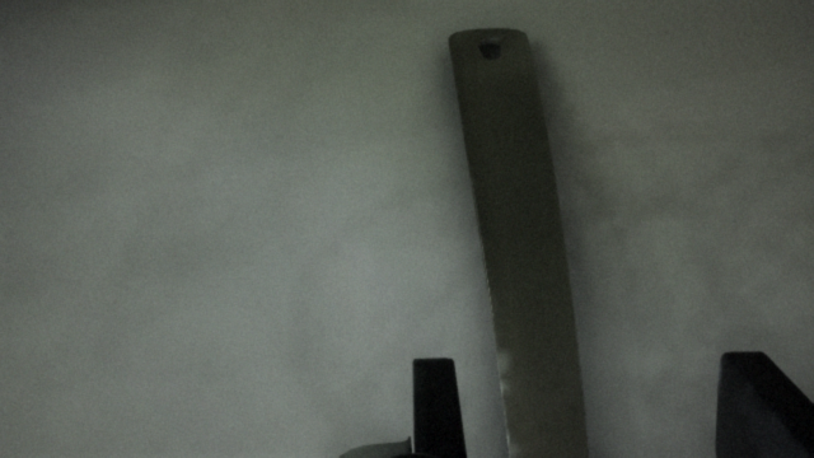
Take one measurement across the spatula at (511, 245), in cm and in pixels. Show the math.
Physical size ≈ 1.9 cm
Endpoints: (481, 250), (564, 238)
Size in the image = √((564 − 481)² + (250 − 238)²) = 84 px
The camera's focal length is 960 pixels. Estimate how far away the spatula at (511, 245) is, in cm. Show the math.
Depth = focal length × physical size ÷ size in the image = 960 × 1.9 ÷ 84 = 21.7 cm
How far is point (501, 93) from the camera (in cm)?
25.7
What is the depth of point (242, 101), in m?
0.276
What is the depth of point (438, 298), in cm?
22.7
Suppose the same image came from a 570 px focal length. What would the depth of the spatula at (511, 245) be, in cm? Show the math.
Depth = focal length × physical size ÷ size in the image = 570 × 1.9 ÷ 84 = 12.9 cm
